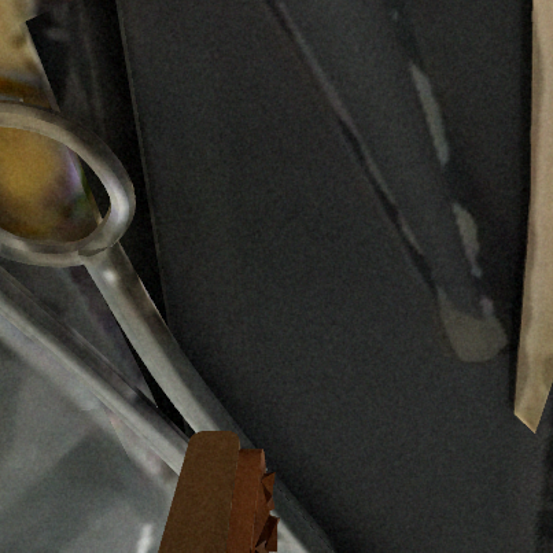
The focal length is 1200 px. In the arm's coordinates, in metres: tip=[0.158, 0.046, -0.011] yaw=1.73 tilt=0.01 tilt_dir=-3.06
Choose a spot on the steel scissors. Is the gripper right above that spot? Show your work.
Steel scissors: at (154, 342)
Spot straight below the gripper: (420, 152)
Error right in the image ≈ -0.036 m
Error up in the image ≈ -0.029 m
Image right, in the arm's axes = (cos(yaw), sin(yaw)) = (cos(1.73), sin(1.73)) = (-0.159, 0.987)
Image up, in the arm's axes = (-sin(yaw), cos(yaw)) = (-0.987, -0.159)
Move = error right × image right + error up × image up = -0.036 × (-0.159, 0.987) + (-0.029) × (-0.987, -0.159) = (0.034, -0.031) m
Goal = tip + move = (0.158, 0.046) + (0.034, -0.031) = (0.192, 0.015) m
Length of the move = √(0.034² + (-0.031)²) = 0.046 m
Lined up (within 0.02 m)? 0.046 ≥ 0.02, so no
